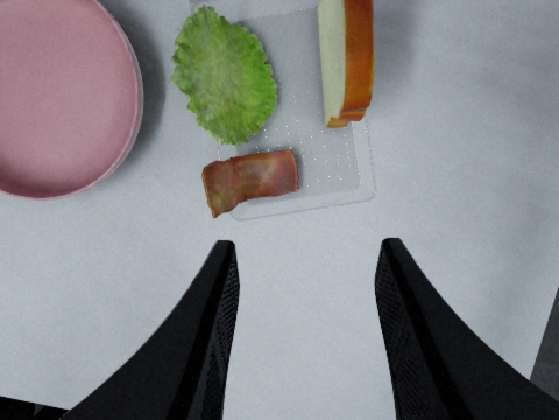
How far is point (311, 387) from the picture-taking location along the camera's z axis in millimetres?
436

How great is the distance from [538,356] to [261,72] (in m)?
1.26

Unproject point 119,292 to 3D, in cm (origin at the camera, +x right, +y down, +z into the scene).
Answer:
(-17.3, 8.9, 43.7)

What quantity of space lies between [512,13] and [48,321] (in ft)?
1.87

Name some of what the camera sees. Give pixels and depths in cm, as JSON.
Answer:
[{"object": "brown meat slice", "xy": [247, 172], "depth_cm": 38.9}, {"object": "green lettuce leaf", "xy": [224, 55], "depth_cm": 36.0}, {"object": "bread slice", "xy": [352, 91], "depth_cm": 25.9}]

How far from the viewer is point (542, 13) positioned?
1.170 feet

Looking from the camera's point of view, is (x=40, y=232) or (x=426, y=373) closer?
(x=426, y=373)

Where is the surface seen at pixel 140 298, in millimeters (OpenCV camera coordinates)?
(-150, 95, 436)

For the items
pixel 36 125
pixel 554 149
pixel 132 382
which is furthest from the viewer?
pixel 36 125

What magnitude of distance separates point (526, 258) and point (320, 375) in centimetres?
24.8

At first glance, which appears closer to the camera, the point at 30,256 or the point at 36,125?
the point at 36,125

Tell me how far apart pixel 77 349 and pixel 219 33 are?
1.212 feet

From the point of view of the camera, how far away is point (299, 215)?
406 mm

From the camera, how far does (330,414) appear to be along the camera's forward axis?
0.44 meters

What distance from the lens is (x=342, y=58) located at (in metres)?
0.26

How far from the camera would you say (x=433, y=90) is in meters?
0.38

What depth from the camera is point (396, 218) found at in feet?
1.31

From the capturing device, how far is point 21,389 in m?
0.47
